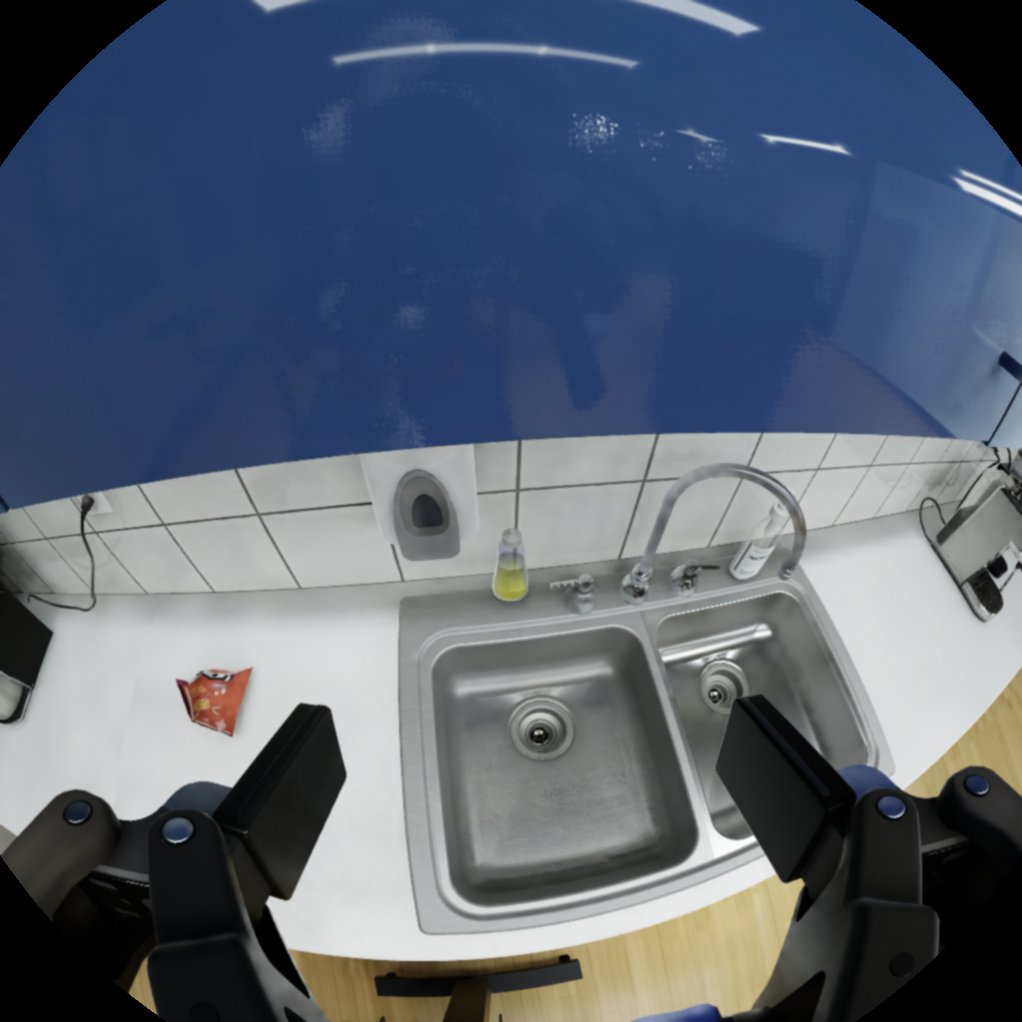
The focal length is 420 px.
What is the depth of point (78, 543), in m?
0.54
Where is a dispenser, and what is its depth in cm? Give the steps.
Pixel: (429, 514)
Edge pixels: (393, 517), (456, 511)
Apparent span = √((456 - 393)² + (517 - 511)²) = 63 px
Physical span ≈ 7.4 cm
Depth = focal length · physical span / apparent span = 420 · 7.4 / 63 = 49.3 cm
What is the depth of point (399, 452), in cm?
42.7
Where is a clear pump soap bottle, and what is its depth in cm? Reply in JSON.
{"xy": [746, 559], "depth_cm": 71.1}
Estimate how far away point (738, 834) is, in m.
0.46
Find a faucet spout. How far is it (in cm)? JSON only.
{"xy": [704, 470], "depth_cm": 50.6}
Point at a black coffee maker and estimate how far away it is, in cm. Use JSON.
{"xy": [48, 634], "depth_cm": 53.9}
